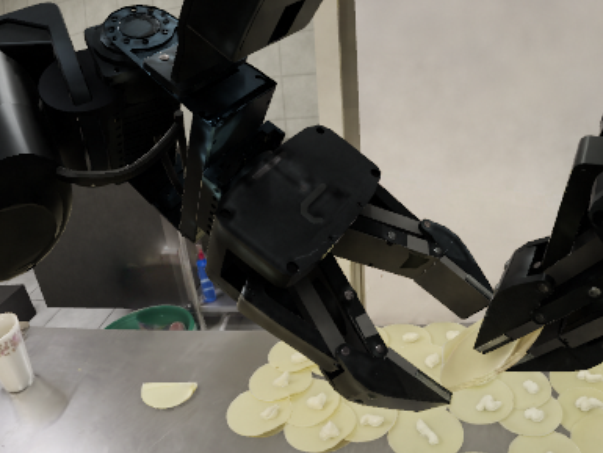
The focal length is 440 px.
Q: Find the depth of point (x=220, y=226).
A: I'd estimate 0.174 metres.
Q: Depth check: which is nearer the camera, point (x=345, y=356) or point (x=536, y=387)?
A: Point (x=345, y=356) is the nearer one.
Q: the depth at point (x=3, y=206)?
A: About 0.158 metres from the camera.
Q: Camera-to-point (x=581, y=386) range?
A: Looks like 0.469 metres.
